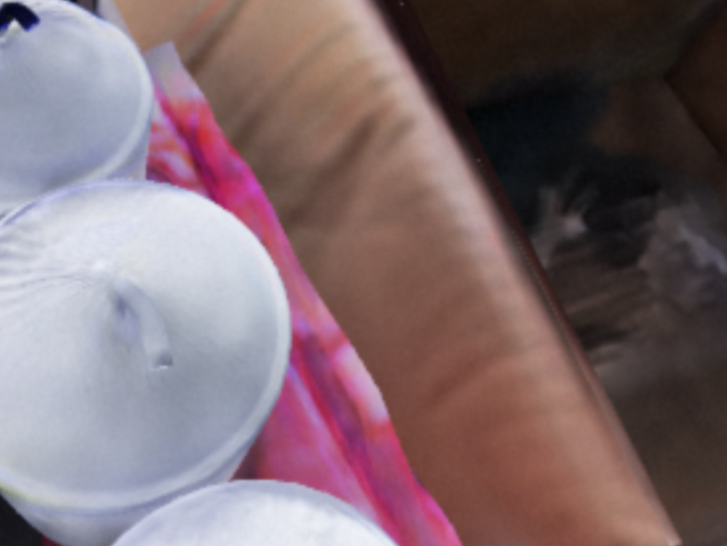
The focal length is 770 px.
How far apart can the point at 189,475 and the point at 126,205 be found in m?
0.031

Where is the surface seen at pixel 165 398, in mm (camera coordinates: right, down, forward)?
(-20, 12, 80)

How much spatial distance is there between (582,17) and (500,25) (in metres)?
0.066

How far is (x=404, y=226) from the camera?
0.644 ft

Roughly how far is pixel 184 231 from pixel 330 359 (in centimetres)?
4.8

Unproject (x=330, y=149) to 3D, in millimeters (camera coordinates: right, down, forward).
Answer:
(-9, -34, 208)

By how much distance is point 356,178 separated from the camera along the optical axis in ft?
0.669

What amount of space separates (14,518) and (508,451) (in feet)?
0.342

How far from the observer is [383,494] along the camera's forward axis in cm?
12.2

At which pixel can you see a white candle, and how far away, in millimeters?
(33, 359), 77 millimeters

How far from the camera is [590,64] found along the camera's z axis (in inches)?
22.78

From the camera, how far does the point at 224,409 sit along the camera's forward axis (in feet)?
0.272

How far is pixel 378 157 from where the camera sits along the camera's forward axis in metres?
0.203

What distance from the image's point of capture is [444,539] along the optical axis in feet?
0.403

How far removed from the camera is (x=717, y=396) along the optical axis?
1.677 feet
